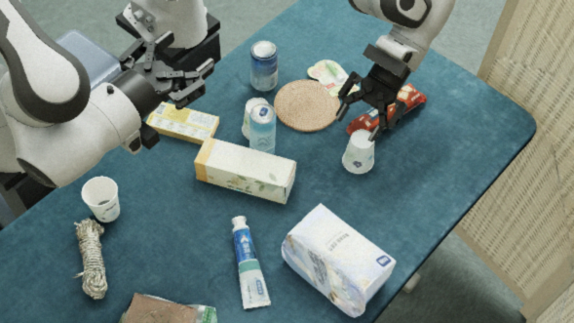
How long is the tissue pack located at (314, 254) in reality? Report lengths in m.
~0.21 m.
What is the width of the tissue pack located at (314, 254)? Report lengths in m.
~0.15 m.
For the log: distance between the white paper cup located at (362, 164) and the tissue pack located at (314, 254)? Report lengths in m.
~0.29 m.
